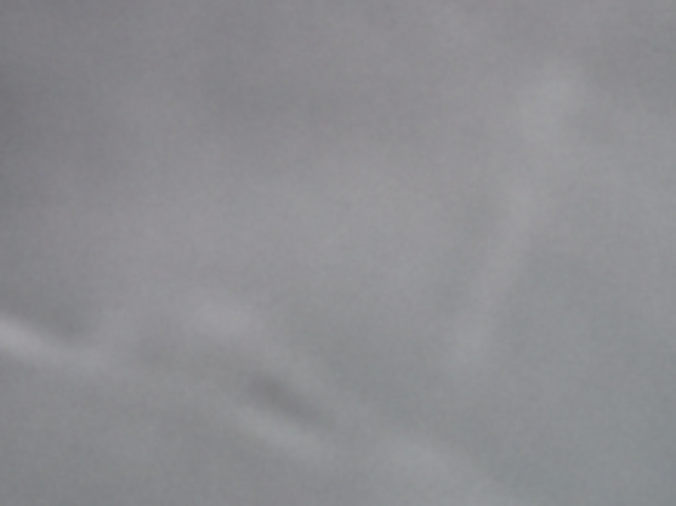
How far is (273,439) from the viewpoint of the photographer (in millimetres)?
176

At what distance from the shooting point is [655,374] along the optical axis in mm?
177

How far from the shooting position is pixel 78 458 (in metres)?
0.17

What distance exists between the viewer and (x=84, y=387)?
0.17 meters

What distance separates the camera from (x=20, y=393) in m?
0.17

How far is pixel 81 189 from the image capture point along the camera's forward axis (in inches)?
6.86

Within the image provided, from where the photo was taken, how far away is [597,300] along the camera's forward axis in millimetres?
176

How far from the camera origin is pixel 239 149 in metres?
0.17

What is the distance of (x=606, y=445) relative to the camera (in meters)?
0.18

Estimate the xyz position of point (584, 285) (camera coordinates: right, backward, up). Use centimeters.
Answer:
(2.0, -17.6, -0.3)
